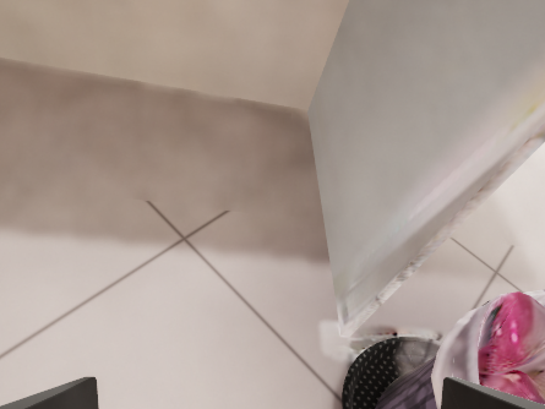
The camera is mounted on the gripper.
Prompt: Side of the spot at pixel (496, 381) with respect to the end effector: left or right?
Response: Right, that's it.

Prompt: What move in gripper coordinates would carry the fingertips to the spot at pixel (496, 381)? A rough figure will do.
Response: Move 26 cm to the right, 19 cm down and 30 cm forward.

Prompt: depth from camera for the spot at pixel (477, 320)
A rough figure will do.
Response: About 35 cm from the camera.

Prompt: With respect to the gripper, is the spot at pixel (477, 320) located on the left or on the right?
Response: I'm going with right.

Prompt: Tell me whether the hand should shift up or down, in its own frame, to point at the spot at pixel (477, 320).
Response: For pointing at the spot at pixel (477, 320), the required vertical shift in gripper coordinates is down.

